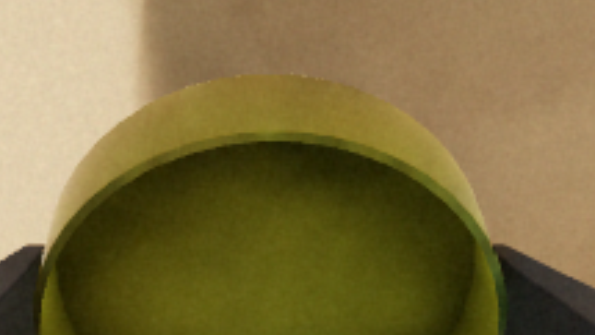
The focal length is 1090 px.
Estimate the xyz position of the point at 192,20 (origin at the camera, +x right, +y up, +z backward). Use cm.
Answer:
(-1.8, 2.5, -18.6)

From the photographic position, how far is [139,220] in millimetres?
136

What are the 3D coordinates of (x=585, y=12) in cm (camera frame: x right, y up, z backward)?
(4.8, 2.6, -19.0)

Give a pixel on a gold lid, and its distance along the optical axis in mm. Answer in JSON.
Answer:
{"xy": [181, 269], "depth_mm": 140}

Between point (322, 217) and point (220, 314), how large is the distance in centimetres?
2.0

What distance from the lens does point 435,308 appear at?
0.146 meters

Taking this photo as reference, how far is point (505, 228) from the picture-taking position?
21.3cm

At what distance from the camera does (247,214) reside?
0.137 metres

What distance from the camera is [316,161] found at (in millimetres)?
134

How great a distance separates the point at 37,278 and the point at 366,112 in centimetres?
4.2

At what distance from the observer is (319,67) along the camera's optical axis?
0.193 m

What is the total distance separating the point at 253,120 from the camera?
11.7 cm

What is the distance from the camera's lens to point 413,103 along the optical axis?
19.7 cm
